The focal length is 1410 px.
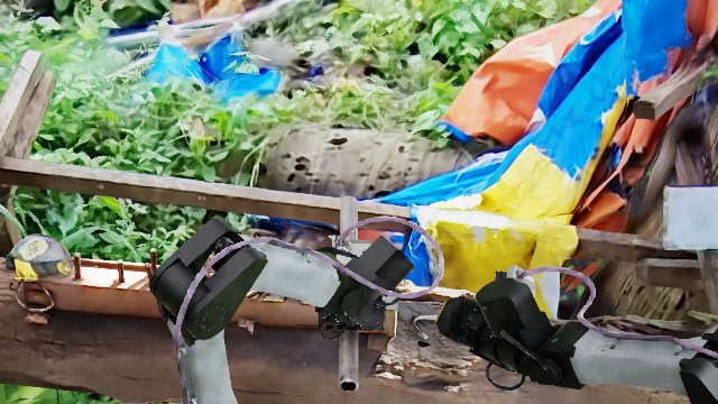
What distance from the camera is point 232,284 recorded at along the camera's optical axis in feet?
5.476

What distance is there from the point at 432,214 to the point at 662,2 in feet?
1.983

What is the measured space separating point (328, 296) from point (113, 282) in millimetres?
477

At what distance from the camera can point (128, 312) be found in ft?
7.217

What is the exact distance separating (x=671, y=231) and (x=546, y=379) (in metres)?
0.880

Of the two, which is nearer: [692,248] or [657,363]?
[657,363]

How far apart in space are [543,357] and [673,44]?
112.0 cm

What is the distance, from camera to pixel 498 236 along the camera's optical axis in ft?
8.831

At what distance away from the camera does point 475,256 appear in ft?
8.936

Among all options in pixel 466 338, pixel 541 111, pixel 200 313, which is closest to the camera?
pixel 200 313

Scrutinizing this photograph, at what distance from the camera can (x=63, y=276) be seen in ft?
7.160

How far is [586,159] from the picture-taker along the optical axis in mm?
2922

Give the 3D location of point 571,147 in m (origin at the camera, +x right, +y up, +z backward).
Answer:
(0.447, 0.115, -2.960)

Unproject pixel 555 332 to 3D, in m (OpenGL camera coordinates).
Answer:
(0.255, -0.169, -1.819)

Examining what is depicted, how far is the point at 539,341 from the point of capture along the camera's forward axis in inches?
71.88

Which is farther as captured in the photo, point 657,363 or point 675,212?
point 675,212

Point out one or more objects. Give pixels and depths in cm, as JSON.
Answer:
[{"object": "long grey pipe", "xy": [349, 366], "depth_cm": 201.4}, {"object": "long pegged rack", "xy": [83, 284], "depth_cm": 217.1}]

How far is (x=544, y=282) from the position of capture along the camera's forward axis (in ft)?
8.841
